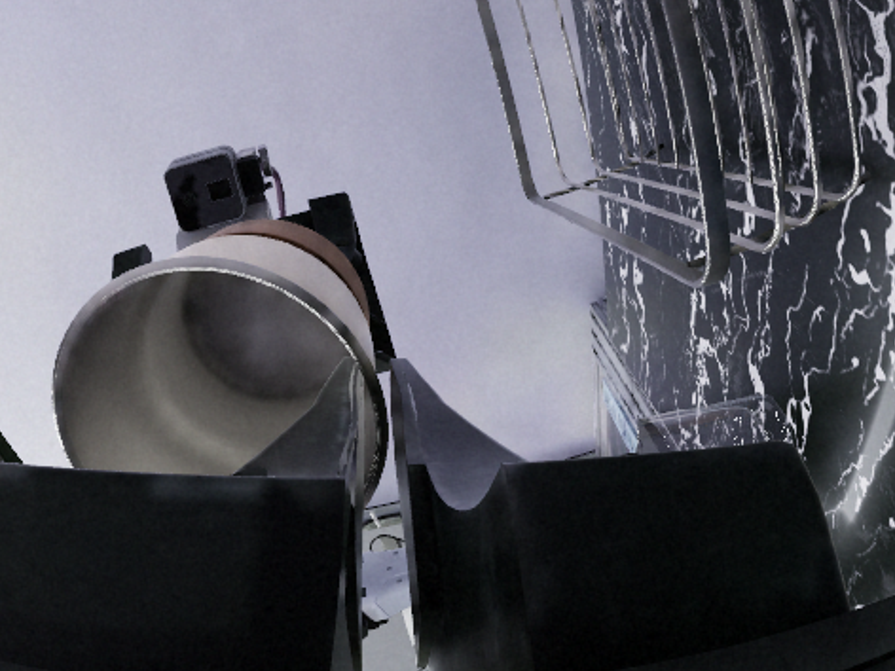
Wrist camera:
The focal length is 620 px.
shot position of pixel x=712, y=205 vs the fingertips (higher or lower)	Higher.
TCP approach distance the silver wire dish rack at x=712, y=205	67 mm.
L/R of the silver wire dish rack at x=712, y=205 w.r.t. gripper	Right.
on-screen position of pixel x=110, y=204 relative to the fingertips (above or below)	Above.
